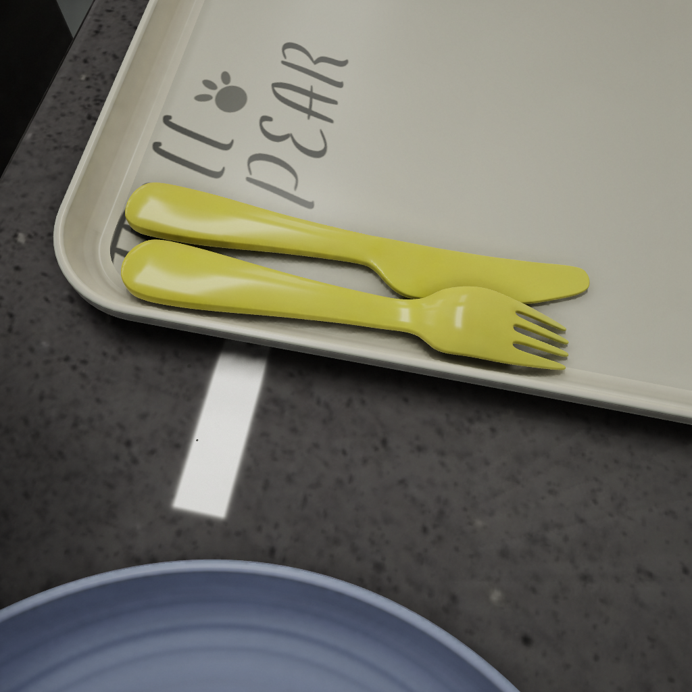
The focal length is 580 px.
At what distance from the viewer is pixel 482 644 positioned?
0.17 metres

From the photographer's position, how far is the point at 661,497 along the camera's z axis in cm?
19.1

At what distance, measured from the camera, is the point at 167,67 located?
0.792 ft

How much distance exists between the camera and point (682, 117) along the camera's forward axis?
0.25 meters

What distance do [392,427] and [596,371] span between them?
74 mm

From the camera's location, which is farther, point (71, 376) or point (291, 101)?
point (291, 101)

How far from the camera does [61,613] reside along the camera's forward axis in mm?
147

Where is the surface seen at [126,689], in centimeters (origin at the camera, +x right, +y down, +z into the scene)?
(-5.9, 9.2, 15.7)

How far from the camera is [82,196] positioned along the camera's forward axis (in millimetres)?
205

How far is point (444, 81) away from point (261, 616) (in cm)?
21.6

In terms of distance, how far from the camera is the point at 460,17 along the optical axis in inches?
10.31

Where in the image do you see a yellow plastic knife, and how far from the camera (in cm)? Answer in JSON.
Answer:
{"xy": [192, 213], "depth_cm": 20.7}

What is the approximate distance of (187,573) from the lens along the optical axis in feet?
0.48

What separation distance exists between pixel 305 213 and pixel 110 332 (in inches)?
3.22

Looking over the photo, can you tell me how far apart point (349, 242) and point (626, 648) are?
15.6 cm

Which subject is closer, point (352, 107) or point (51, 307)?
point (51, 307)

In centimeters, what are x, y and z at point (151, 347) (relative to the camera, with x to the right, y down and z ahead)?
(-6.7, 0.0, 20.0)

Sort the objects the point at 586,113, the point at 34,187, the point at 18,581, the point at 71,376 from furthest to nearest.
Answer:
the point at 586,113 → the point at 34,187 → the point at 71,376 → the point at 18,581

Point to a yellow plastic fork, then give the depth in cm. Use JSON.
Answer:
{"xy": [200, 278], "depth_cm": 19.8}
